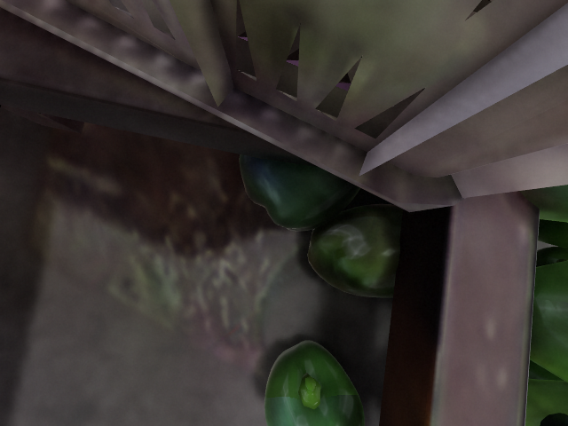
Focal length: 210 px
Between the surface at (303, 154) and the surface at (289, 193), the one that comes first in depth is the surface at (303, 154).
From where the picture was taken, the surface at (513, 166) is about 69 millimeters away.
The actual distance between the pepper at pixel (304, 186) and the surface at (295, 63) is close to 70 millimeters.
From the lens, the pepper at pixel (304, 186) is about 142 millimeters away.
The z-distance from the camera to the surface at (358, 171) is 89 millimeters.
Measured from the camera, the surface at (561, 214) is 109 millimeters away.
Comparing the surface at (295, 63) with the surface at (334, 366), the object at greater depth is the surface at (334, 366).
